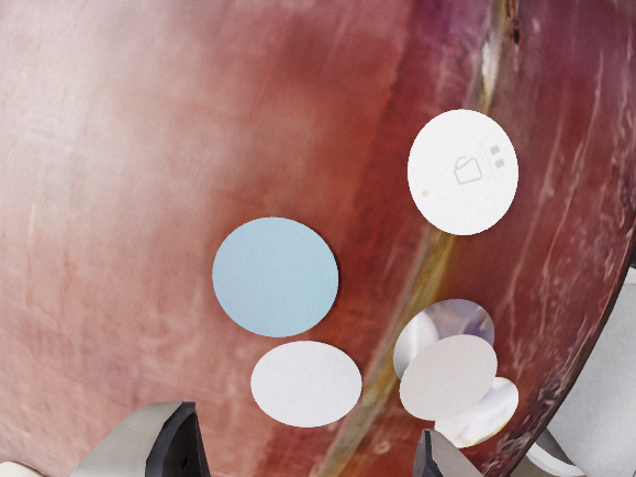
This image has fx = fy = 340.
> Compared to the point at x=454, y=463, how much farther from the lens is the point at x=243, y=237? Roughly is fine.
roughly 7 centimeters
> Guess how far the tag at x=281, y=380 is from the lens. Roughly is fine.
roughly 15 centimeters
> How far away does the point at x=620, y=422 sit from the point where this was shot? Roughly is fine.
roughly 16 centimeters
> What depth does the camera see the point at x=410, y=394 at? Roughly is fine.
roughly 15 centimeters
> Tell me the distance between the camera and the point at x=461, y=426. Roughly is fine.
roughly 16 centimeters
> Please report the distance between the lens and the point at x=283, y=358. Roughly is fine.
roughly 15 centimeters
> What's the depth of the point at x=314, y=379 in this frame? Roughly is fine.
roughly 15 centimeters
